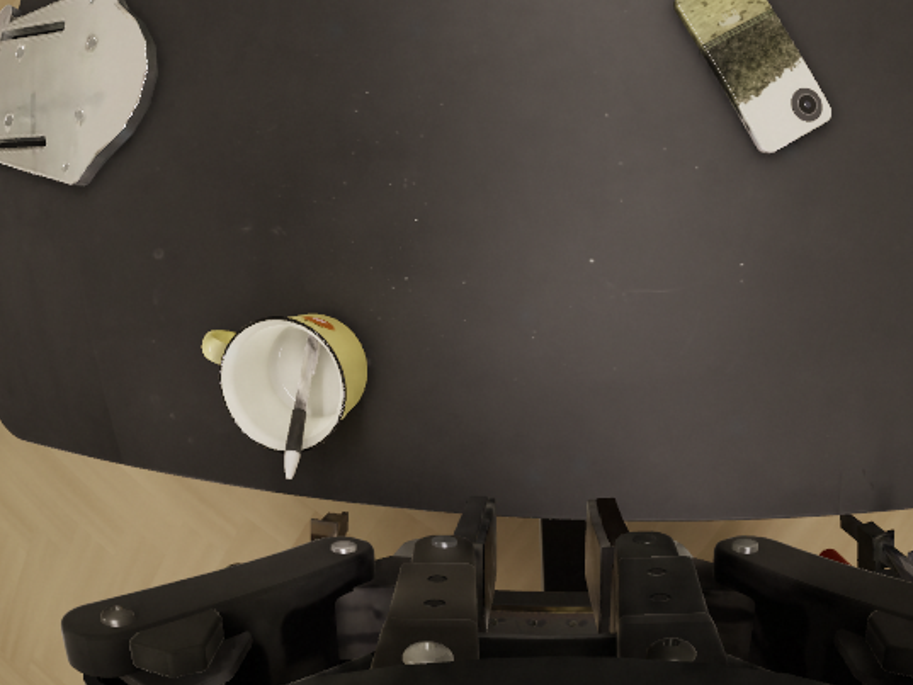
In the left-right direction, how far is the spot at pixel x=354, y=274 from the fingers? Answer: 146mm to the left
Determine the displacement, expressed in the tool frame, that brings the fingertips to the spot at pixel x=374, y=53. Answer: 133mm to the left, 272mm up, 311mm forward
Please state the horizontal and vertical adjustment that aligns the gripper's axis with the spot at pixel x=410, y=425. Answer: 103mm to the left, 25mm down
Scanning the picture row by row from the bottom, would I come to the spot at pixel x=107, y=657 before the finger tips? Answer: yes
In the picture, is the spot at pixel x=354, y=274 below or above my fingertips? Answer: above
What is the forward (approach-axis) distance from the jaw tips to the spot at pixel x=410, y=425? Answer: roughly 343mm
